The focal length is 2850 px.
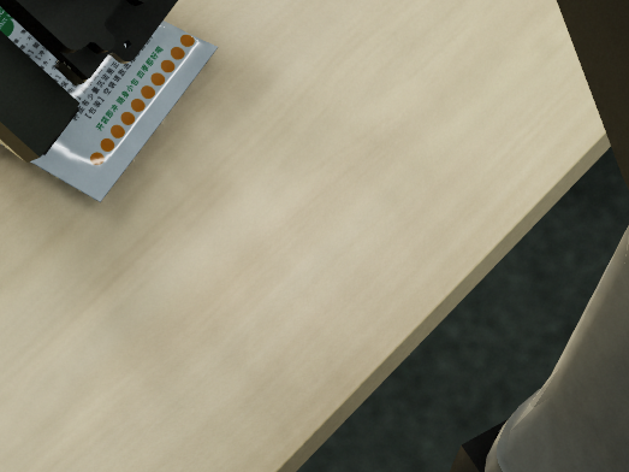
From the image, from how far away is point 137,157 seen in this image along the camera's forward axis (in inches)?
36.13

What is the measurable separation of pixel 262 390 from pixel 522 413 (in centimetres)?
22.2

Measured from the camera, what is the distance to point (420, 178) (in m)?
0.920

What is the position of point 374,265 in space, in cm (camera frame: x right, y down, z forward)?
(1.9, 0.9, 90.5)

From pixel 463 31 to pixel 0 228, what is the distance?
0.553ft

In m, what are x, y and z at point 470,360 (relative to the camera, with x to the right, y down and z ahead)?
(0.089, 0.071, 1.628)

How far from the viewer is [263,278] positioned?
0.900 meters

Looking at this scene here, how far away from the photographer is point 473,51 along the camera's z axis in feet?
3.096

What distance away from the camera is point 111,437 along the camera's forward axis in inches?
34.33

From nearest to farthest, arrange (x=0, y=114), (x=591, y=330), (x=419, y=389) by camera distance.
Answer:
(x=591, y=330), (x=0, y=114), (x=419, y=389)

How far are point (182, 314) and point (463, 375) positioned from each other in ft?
2.439

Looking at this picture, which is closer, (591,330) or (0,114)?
(591,330)

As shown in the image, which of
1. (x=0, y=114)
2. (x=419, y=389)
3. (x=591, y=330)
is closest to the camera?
(x=591, y=330)

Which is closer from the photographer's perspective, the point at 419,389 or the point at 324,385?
the point at 324,385

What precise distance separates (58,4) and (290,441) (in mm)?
154

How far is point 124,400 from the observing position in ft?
2.880

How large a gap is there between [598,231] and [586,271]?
0.028 m

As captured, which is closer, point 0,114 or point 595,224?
point 0,114

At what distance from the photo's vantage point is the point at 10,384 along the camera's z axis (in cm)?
87.8

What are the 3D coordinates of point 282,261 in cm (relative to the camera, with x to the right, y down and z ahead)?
(-1.0, 0.8, 90.3)

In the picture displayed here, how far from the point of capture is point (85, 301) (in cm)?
89.3

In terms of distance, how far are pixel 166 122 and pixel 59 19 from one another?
0.351 ft

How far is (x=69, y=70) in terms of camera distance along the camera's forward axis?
835 millimetres
